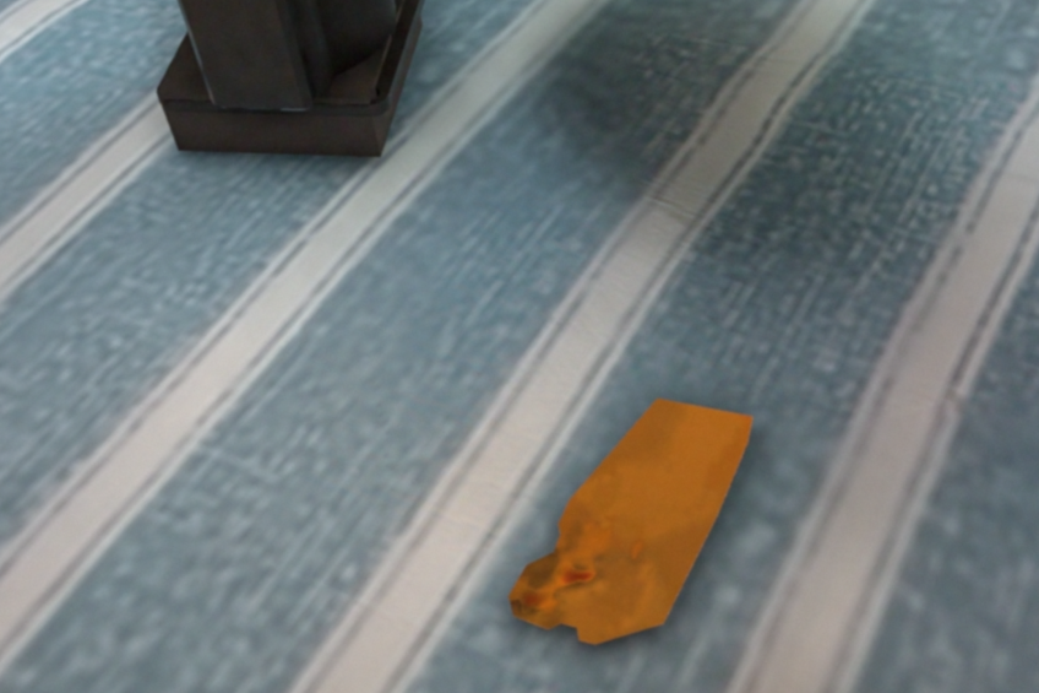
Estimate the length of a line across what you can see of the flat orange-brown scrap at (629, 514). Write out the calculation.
Physical span ≈ 2.9 cm
Edges: (578, 489), (700, 550)
Span in pixels = √((700 − 578)² + (550 − 489)²) = 136 px
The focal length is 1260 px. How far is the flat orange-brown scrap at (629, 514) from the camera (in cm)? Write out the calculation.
Depth = focal length × physical span / span in pixels = 1260 × 2.9 / 136 = 26.9 cm
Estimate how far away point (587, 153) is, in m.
0.347
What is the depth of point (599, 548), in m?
0.258
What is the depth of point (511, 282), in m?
0.316
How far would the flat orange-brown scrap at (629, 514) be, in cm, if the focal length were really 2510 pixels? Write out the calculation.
Depth = focal length × physical span / span in pixels = 2510 × 2.9 / 136 = 53.5 cm
